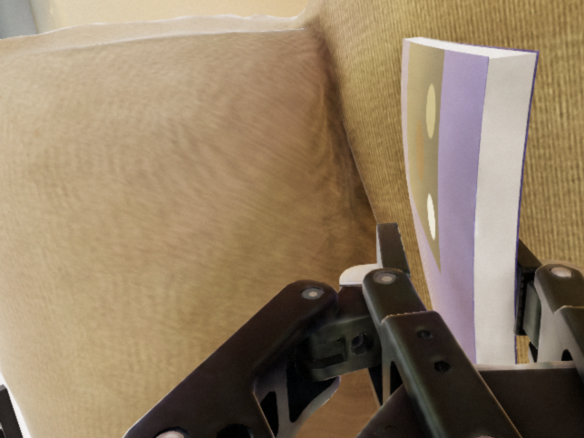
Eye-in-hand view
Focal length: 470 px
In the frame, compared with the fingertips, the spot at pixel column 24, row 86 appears higher.
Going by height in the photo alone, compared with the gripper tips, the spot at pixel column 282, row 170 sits higher.
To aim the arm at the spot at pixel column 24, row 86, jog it 240 mm left and 41 mm up.
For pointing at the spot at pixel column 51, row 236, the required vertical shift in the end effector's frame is down.
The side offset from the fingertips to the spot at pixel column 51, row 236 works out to 225 mm left.
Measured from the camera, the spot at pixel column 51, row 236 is 304 mm away.
